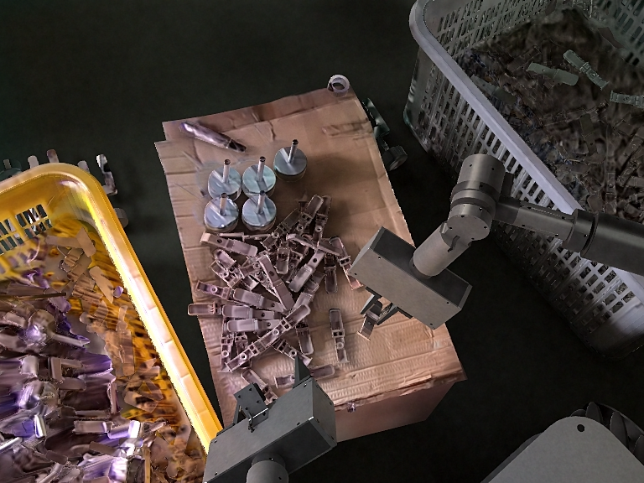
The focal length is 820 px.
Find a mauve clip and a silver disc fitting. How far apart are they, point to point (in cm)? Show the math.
Mauve clip: at (365, 333), depth ≈ 119.6 cm
Silver disc fitting: at (262, 175), depth ≈ 145.7 cm
Offset in the image plane ≈ 29.5 cm
Depth offset = 145.7 - 119.6 = 26.1 cm
Distance = √(offset in the image plane² + depth offset²) = √(29.5² + 26.1²) = 39.4 cm
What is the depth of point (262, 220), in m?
1.422
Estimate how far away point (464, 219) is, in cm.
97.1
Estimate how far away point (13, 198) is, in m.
1.464
